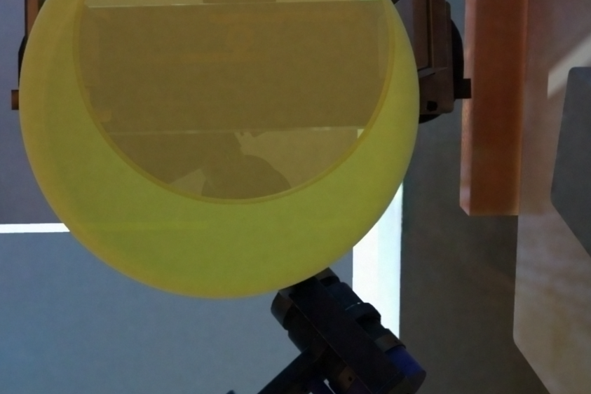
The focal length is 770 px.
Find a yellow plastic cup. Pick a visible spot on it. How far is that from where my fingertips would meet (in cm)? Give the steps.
Where the fingertips would meet: at (237, 138), depth ≈ 9.0 cm
Yellow plastic cup: at (189, 76), depth ≈ 10.6 cm
Forward = object depth - fingertip depth = 10.6 - 9.0 = 1.6 cm
Right of the fingertips ≈ -0.7 cm
Down from the fingertips ≈ -0.8 cm
Total distance = √(forward² + right² + down²) = √(1.6² + (-0.7)² + (-0.8)²) = 1.9 cm
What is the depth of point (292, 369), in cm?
70.2
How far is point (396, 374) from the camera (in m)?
0.652
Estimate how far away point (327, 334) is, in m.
0.686
